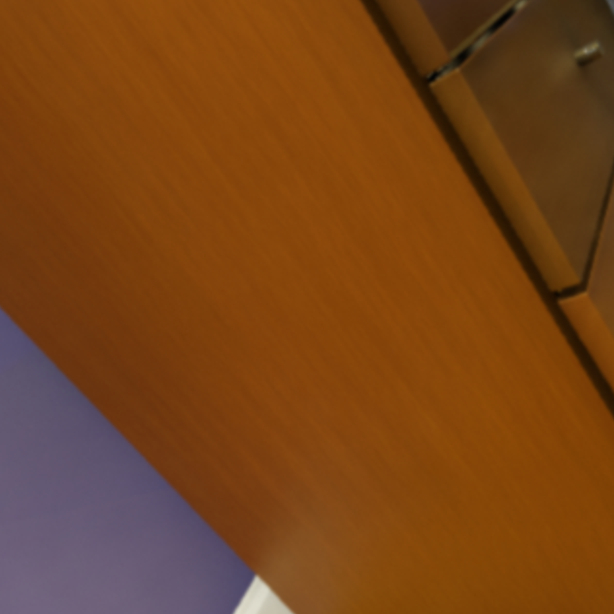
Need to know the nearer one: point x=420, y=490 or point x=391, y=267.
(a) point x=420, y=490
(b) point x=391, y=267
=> b
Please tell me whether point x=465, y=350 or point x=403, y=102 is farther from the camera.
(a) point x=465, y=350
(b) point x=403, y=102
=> a
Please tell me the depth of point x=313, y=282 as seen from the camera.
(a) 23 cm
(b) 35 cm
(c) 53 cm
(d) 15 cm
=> b
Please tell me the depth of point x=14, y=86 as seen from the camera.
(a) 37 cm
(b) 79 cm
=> a
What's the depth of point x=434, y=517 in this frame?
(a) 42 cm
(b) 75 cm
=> a
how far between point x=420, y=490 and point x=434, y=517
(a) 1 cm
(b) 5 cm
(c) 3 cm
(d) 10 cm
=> c
